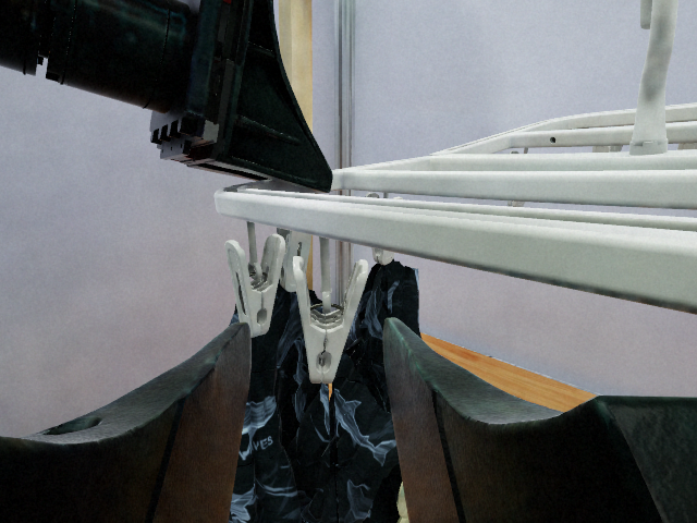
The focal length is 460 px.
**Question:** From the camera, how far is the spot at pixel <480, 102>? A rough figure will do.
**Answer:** 31 inches.

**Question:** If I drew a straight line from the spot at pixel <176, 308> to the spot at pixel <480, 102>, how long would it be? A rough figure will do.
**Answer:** 24 inches.

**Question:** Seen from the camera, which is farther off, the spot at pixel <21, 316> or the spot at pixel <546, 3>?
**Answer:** The spot at pixel <546, 3>.

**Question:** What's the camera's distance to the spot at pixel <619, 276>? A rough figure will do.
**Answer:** 3 inches.

